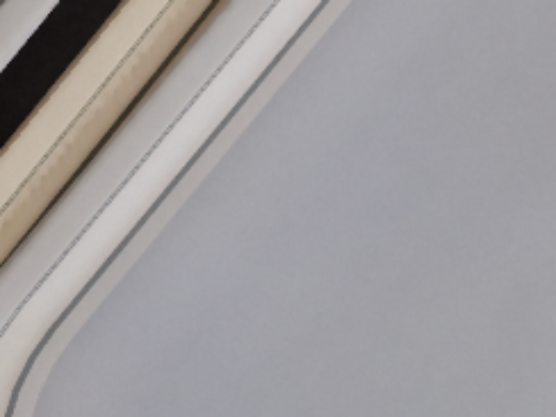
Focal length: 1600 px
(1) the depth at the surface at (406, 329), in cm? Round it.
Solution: 38cm.
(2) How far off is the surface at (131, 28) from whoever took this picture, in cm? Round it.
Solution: 35cm.
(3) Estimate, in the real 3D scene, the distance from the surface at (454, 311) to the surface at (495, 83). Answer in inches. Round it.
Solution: 2in.
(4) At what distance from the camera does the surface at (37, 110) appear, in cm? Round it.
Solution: 34cm.
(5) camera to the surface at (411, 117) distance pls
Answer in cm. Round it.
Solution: 38cm.
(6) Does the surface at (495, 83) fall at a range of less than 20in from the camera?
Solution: Yes.
